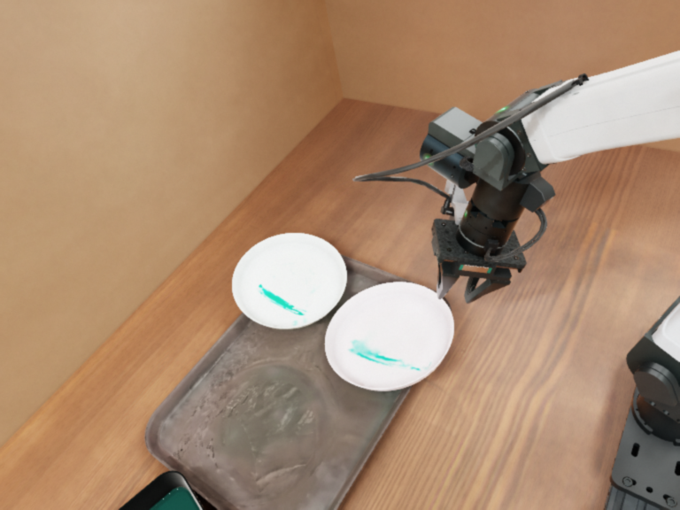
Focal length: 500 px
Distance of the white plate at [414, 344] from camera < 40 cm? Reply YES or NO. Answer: NO
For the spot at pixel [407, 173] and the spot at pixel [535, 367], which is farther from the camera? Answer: spot at pixel [407, 173]
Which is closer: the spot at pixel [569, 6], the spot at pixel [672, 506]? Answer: spot at pixel [672, 506]
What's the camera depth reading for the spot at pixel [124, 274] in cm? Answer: 82.9
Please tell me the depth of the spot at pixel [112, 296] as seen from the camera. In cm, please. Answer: 82.2
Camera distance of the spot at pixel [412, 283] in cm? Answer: 75.0
